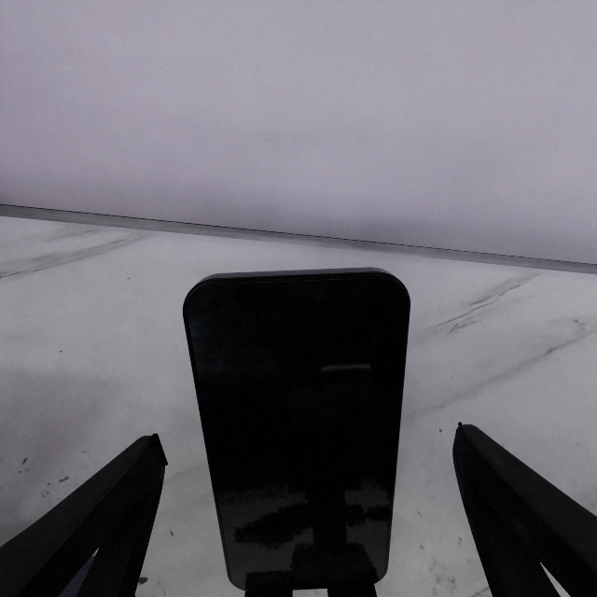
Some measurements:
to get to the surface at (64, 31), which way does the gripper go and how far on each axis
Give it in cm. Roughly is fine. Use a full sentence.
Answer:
Relative to the jaws and in their own frame, the surface at (64, 31) is 15 cm left, 14 cm up and 20 cm forward.
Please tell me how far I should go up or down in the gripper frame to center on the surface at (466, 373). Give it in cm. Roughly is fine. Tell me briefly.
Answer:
It's 8 cm down.
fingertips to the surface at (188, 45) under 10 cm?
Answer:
no
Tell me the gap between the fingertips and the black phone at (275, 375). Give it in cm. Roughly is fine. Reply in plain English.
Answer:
Distance from the fingertips to the black phone at (275, 375): 2 cm.
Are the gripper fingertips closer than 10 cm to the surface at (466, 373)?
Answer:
no
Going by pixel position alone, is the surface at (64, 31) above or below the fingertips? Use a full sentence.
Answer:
In the shot, the surface at (64, 31) is above the fingertips.
